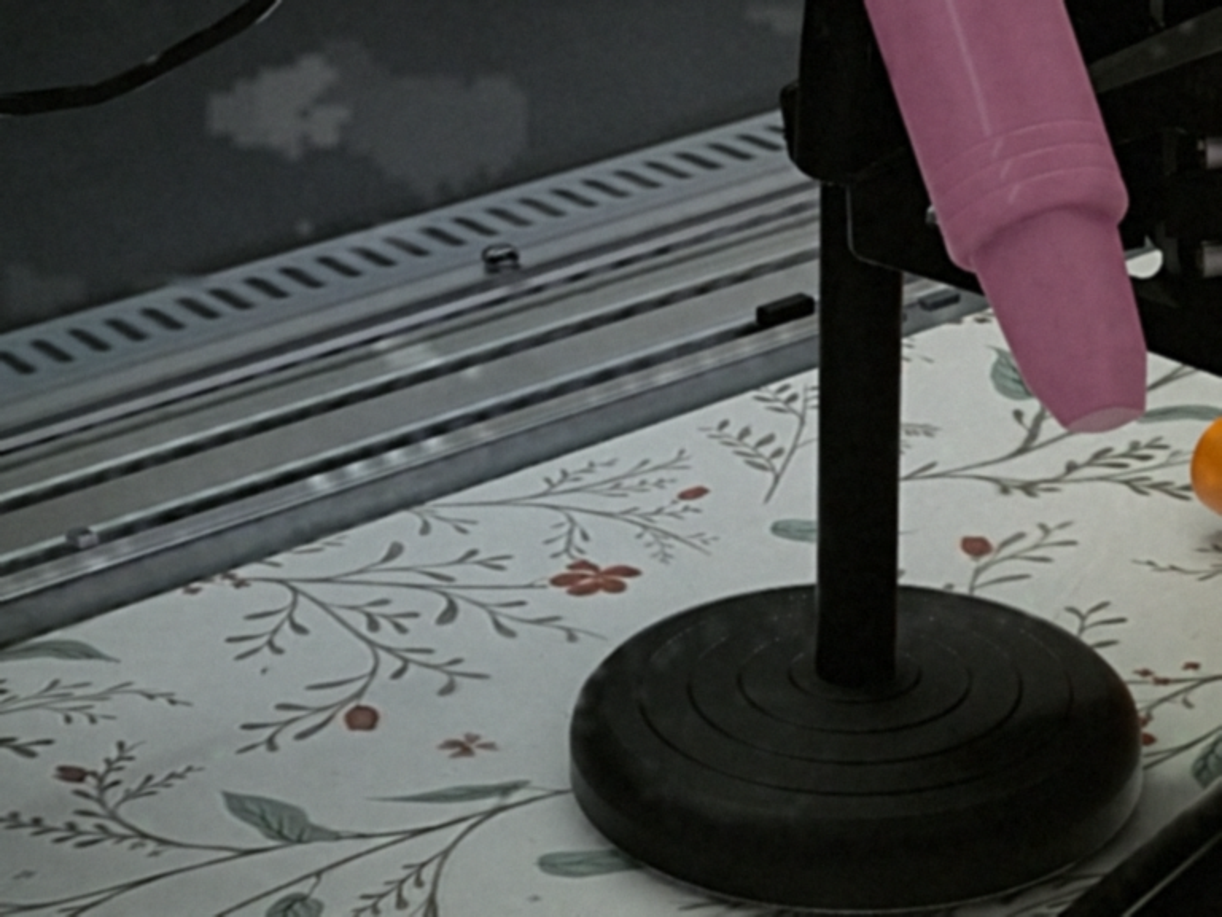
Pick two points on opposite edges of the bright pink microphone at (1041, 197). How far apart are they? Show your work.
Actual span ≈ 3.2 cm
Edges: (942, 231), (1119, 171)
Span in the image = √((1119 − 942)² + (231 − 171)²) = 187 px
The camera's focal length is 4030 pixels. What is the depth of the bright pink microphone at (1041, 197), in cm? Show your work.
Distance from the camera = focal length × actual span ÷ span in the image = 4030 × 3.2 ÷ 187 = 69.0 cm
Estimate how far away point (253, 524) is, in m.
0.928
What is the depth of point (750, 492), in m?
0.934
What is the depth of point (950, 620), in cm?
82.7
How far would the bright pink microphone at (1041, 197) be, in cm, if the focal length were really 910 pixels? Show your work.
Distance from the camera = focal length × actual span ÷ span in the image = 910 × 3.2 ÷ 187 = 15.6 cm
